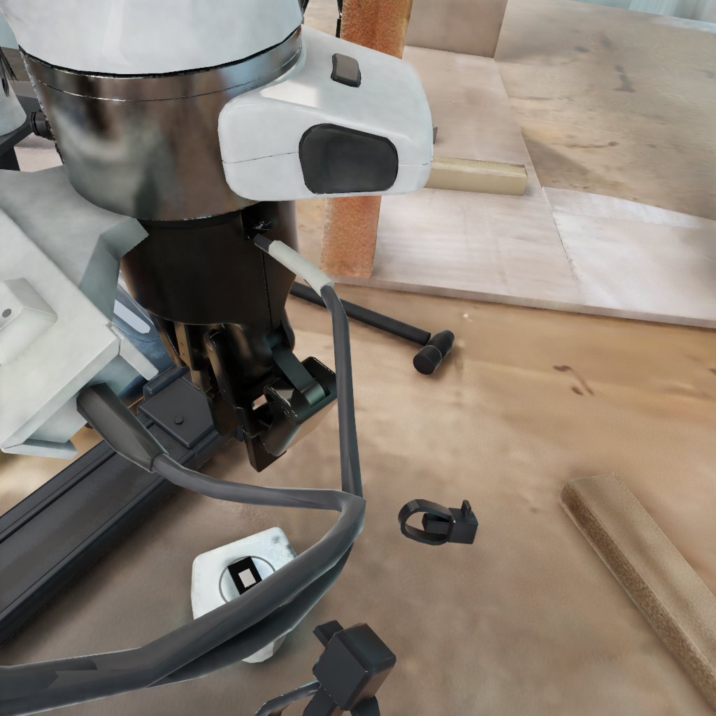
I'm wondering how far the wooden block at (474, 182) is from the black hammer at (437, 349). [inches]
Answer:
About 13.5 in apart.
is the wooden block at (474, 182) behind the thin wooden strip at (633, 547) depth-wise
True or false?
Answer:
true
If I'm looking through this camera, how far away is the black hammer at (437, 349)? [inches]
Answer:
About 21.8 in from the camera.
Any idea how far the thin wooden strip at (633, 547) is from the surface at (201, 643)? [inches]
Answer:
16.2 in or so.
